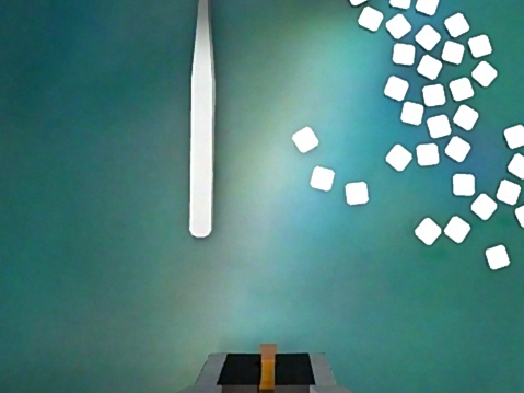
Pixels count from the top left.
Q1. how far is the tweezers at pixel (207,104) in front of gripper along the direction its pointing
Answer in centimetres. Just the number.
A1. 3

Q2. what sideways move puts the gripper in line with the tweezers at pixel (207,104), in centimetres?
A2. left 3

